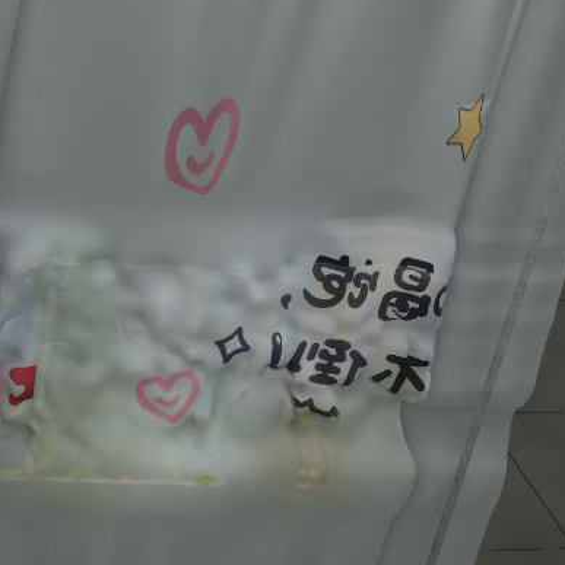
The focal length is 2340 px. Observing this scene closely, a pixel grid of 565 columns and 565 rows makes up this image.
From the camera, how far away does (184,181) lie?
13.398 feet

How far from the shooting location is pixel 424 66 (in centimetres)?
414.7

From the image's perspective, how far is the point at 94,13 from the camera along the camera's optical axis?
3.867m

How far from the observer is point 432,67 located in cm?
415.6

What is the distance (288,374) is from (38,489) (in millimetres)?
508

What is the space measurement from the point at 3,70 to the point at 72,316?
50.3 cm

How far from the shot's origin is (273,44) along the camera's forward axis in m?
3.978

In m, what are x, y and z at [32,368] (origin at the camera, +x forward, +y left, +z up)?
(4.189, 0.446, -0.154)

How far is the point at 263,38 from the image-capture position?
3978 millimetres

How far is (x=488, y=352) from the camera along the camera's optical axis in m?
4.500

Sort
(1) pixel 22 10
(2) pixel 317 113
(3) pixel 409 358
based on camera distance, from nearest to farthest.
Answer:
(1) pixel 22 10 → (2) pixel 317 113 → (3) pixel 409 358

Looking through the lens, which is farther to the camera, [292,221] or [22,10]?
[292,221]

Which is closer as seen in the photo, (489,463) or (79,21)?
(79,21)

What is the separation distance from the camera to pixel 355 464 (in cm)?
450.4

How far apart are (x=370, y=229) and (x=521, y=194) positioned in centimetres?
29.9

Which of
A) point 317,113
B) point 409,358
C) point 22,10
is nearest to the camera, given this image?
point 22,10

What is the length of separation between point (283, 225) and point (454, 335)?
456 millimetres

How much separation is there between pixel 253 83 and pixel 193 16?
6.71 inches

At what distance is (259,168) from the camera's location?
13.484ft

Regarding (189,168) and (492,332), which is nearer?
(189,168)

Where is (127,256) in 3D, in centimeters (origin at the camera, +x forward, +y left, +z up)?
(414.5, 27.4, 4.7)

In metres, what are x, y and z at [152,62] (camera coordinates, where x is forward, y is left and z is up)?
(3.940, 0.219, 0.371)

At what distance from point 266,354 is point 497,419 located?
0.568 metres
